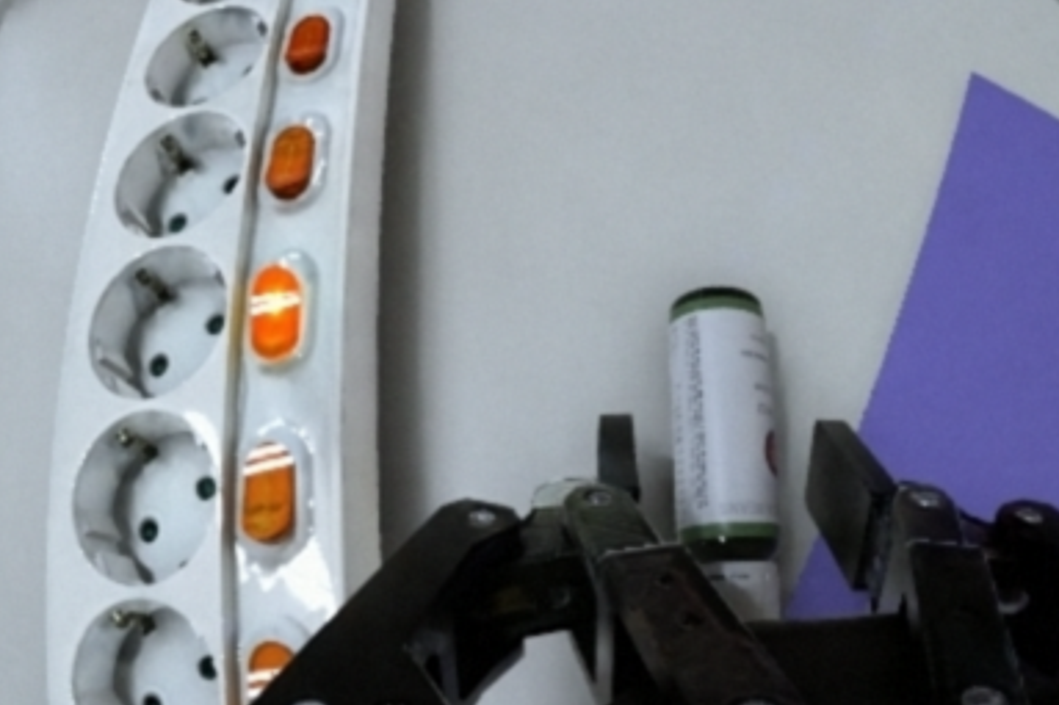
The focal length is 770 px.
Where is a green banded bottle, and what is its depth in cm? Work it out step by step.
Pixel: (742, 474)
Edge pixels: (675, 455), (776, 450)
Size in pixels = √((776 − 675)² + (455 − 450)²) = 101 px
True size ≈ 2.3 cm
Distance from the camera = focal length × true size / size in pixels = 770 × 2.3 / 101 = 17.5 cm
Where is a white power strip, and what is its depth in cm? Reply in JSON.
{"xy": [233, 150], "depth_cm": 19.0}
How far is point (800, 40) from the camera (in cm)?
22.9
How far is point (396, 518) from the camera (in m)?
0.188
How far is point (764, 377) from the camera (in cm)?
17.7
